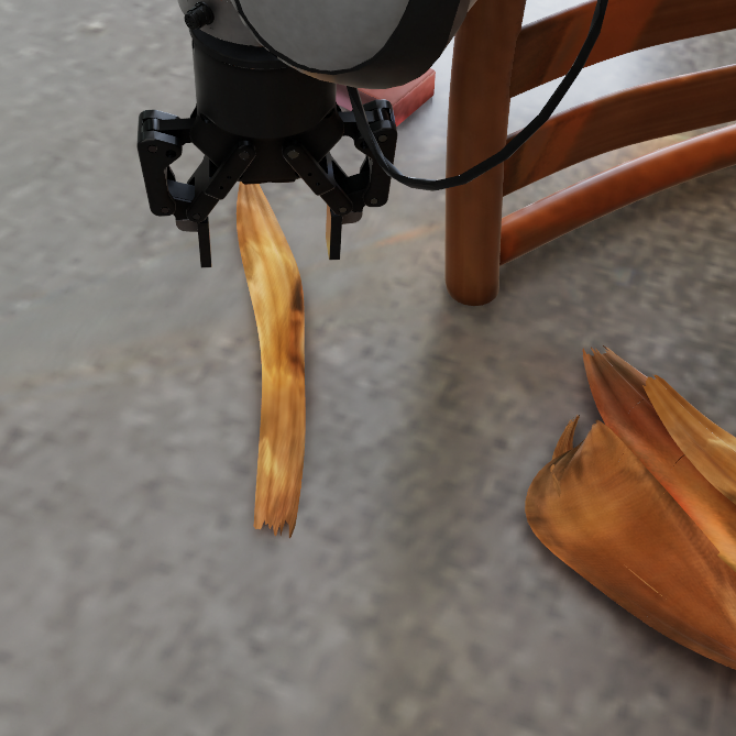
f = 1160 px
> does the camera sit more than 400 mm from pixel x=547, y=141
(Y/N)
Y.
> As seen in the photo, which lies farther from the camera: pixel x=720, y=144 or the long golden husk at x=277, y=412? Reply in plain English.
Of pixel x=720, y=144 and the long golden husk at x=277, y=412, the one with the larger depth is pixel x=720, y=144.
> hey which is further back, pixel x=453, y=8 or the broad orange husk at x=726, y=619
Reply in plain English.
Depth comparison of pixel x=453, y=8 and the broad orange husk at x=726, y=619: the farther is the broad orange husk at x=726, y=619.
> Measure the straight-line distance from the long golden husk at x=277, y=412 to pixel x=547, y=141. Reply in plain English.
Pixel x=547, y=141 lies at a distance from the long golden husk at x=277, y=412 of about 238 mm.
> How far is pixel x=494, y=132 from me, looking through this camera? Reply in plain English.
The distance between the camera and pixel x=494, y=132 comes out to 684 mm.
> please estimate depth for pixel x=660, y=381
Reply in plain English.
The distance between the camera and pixel x=660, y=381 comes out to 715 mm.
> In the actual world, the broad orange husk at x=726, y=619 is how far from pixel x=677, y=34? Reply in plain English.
The broad orange husk at x=726, y=619 and pixel x=677, y=34 are 348 mm apart.
